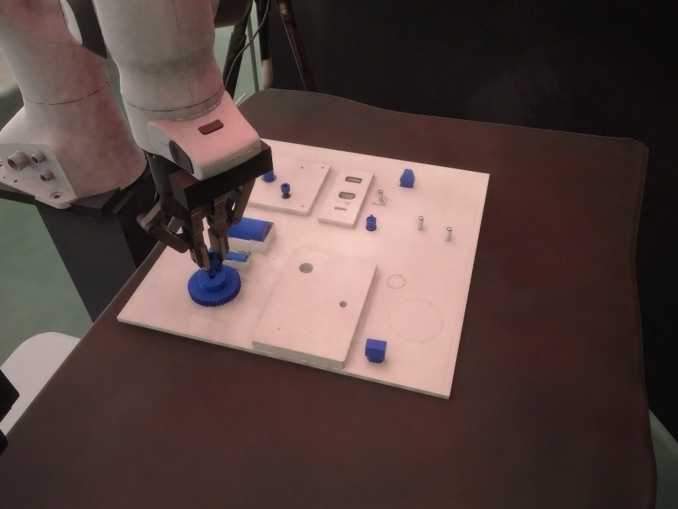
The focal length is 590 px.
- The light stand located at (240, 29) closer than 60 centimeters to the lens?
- No.
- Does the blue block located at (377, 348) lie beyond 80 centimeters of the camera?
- No.
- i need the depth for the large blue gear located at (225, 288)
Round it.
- Approximately 70 centimeters.
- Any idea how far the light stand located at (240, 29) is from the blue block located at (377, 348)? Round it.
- Approximately 68 centimeters.
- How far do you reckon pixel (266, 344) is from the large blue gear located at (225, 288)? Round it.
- Approximately 10 centimeters.
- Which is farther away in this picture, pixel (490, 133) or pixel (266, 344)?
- Pixel (490, 133).
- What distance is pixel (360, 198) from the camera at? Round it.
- Approximately 82 centimeters.
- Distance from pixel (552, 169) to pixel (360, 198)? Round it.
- Approximately 29 centimeters.
